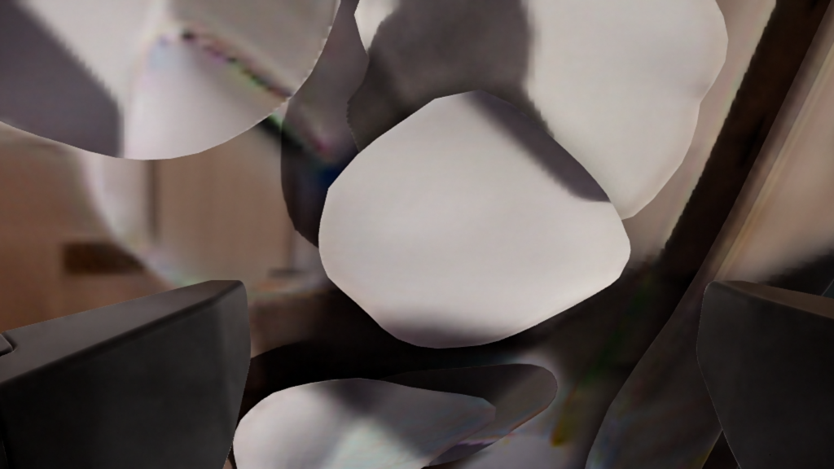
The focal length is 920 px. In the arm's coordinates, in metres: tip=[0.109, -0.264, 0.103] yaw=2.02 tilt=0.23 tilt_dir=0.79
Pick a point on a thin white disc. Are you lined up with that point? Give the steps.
Thin white disc: pixel (401, 237)
Going straight down, the gripper lands at: (458, 228)
Error right in the image ≈ -0.007 m
Error up in the image ≈ -0.003 m
Image right, in the arm's axes = (cos(yaw), sin(yaw)) = (cos(2.02), sin(2.02)) = (-0.434, 0.901)
Image up, in the arm's axes = (-sin(yaw), cos(yaw)) = (-0.901, -0.434)
Move = error right × image right + error up × image up = -0.007 × (-0.434, 0.901) + (-0.003) × (-0.901, -0.434) = (0.006, -0.005) m
Target = tip + move = (0.109, -0.264) + (0.006, -0.005) = (0.115, -0.269) m
Distance to move = √(0.006² + (-0.005)²) = 0.008 m
Lined up (within 0.02 m)? 0.008 < 0.02, so yes
